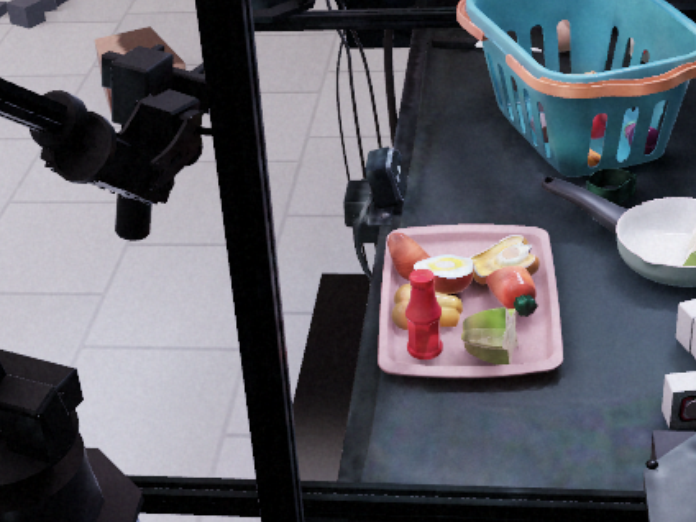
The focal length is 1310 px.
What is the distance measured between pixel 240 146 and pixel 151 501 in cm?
43.9

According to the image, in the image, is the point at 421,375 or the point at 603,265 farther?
the point at 603,265

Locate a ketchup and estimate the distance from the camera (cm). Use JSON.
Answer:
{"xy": [421, 322], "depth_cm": 105.1}

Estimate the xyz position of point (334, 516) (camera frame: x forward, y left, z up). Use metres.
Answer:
(0.931, 0.010, -0.181)

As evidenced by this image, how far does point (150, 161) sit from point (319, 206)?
187.9cm

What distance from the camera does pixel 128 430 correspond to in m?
2.200

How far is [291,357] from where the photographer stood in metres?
2.340

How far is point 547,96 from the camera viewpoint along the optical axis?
1.246 meters

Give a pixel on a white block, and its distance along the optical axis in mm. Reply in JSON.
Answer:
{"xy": [685, 404], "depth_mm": 976}

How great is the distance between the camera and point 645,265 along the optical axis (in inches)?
44.36

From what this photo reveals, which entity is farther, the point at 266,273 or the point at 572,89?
the point at 572,89

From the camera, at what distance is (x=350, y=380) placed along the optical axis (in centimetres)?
224.3

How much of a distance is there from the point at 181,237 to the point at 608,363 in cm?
173.9

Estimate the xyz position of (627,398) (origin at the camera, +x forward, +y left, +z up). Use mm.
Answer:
(1023, -218, -107)

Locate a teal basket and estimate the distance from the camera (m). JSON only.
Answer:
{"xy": [512, 0], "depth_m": 1.408}

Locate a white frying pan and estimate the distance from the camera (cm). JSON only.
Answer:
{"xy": [667, 228], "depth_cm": 120.9}

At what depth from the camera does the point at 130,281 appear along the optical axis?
8.454 feet

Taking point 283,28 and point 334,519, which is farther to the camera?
point 283,28

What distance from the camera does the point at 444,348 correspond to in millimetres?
1085

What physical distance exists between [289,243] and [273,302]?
6.662 ft

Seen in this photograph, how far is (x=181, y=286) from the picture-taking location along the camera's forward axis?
255.1 cm
